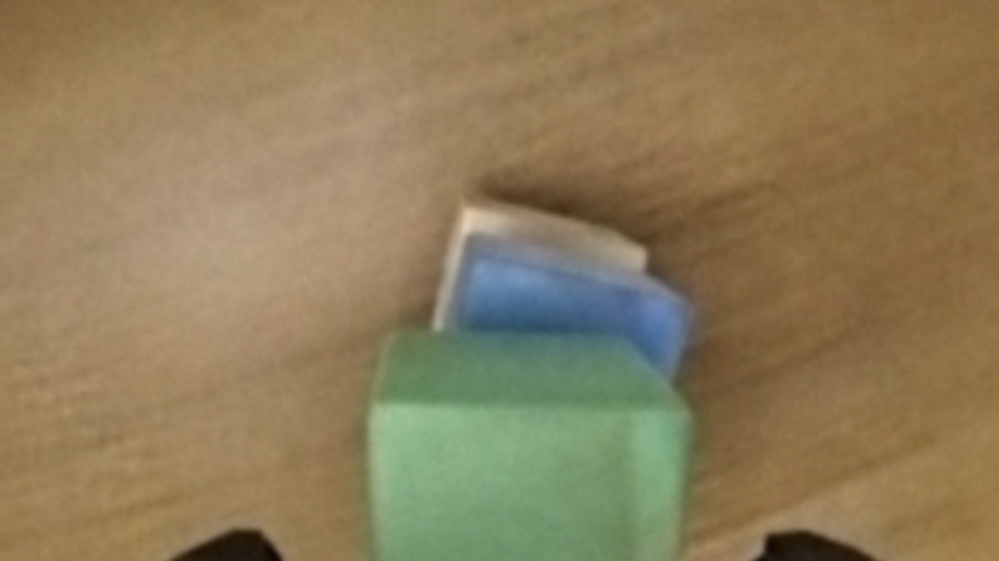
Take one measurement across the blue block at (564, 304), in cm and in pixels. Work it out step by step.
Actual size ≈ 3.0 cm
Endpoints: (456, 277), (685, 335)
Apparent size = √((685 - 456)² + (335 - 277)²) = 236 px
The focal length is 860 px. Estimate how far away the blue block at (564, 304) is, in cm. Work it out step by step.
Depth = focal length · actual size / apparent size = 860 · 3.0 / 236 = 10.9 cm
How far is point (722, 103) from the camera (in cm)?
15.9
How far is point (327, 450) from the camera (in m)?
0.164
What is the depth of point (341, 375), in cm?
16.3
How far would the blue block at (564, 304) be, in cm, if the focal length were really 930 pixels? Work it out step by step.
Depth = focal length · actual size / apparent size = 930 · 3.0 / 236 = 11.8 cm
